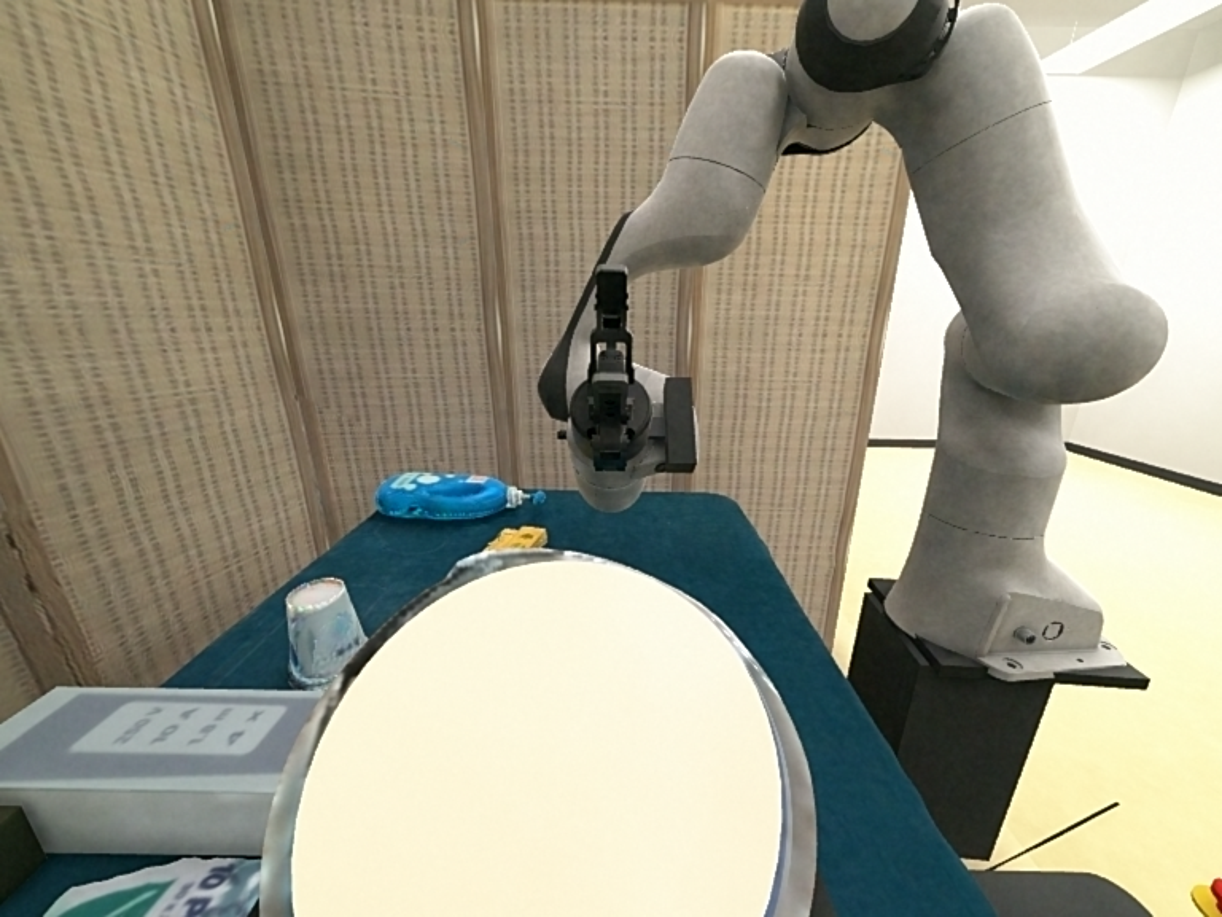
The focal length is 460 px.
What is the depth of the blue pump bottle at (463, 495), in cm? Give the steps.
Real size ≈ 29.2 cm
Endpoints: (375, 495), (545, 495)
Size in the image = 545 − 375 = 170 px
Distance from the camera = focal length × real size / size in the image = 460 × 29.2 / 170 = 79.0 cm
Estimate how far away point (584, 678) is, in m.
0.092
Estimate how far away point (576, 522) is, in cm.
82.7
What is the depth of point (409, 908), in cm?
6.5
